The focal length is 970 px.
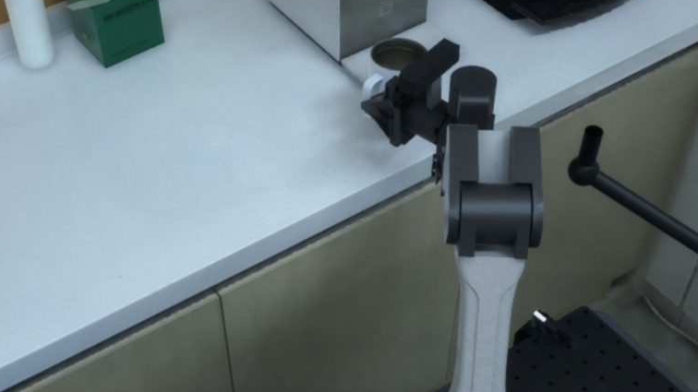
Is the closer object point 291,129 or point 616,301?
point 291,129

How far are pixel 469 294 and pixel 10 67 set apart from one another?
3.211 feet

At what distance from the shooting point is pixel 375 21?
1.569 m

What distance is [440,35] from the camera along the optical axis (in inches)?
63.52

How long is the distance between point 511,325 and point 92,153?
3.226 feet

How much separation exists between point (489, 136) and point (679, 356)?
1.431 metres

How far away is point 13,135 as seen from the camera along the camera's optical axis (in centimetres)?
147.3

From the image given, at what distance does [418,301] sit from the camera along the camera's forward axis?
1.724 metres

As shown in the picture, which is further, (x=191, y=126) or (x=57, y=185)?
(x=191, y=126)

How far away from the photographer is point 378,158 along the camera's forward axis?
56.72 inches

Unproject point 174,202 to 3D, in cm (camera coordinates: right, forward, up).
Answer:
(-25.1, 137.3, -0.9)

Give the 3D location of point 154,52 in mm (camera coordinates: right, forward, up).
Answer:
(-328, 1621, 243)

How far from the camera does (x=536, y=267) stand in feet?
6.302

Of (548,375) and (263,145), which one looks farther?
(263,145)

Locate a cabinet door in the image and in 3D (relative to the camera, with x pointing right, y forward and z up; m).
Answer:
[329,370], at (-0.035, 1.687, -0.306)

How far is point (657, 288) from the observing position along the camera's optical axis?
2.241 metres

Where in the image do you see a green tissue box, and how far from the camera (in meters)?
(100, 17), 1.523 meters

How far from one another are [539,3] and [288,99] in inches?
18.00

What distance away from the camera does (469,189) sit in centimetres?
95.2
